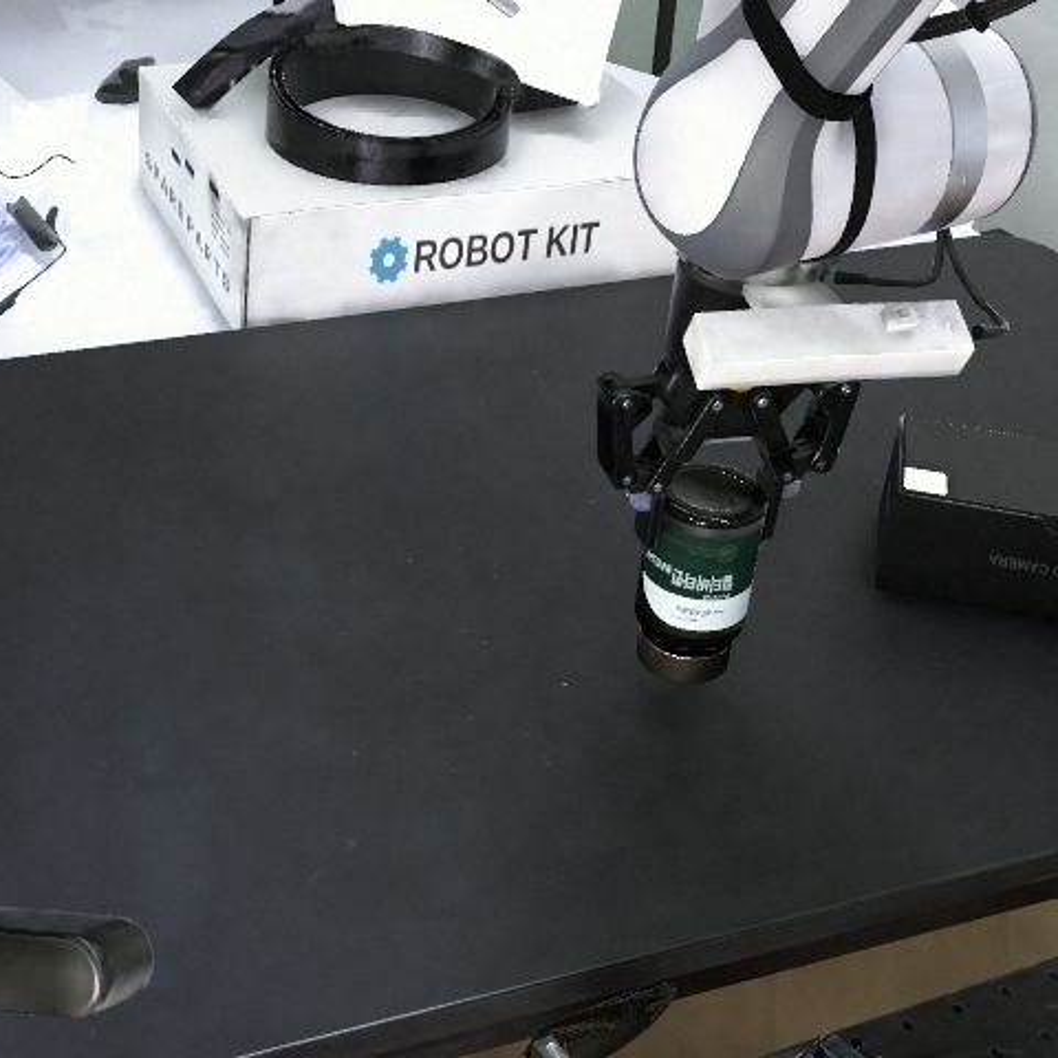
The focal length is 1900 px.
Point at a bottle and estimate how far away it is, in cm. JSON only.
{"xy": [715, 514], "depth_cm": 103.4}
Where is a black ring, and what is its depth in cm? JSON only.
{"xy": [393, 65], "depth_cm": 165.8}
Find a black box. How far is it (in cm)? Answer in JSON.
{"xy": [959, 565], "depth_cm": 121.3}
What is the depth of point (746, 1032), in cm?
188.1
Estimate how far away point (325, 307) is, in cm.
152.3
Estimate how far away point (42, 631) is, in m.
1.153
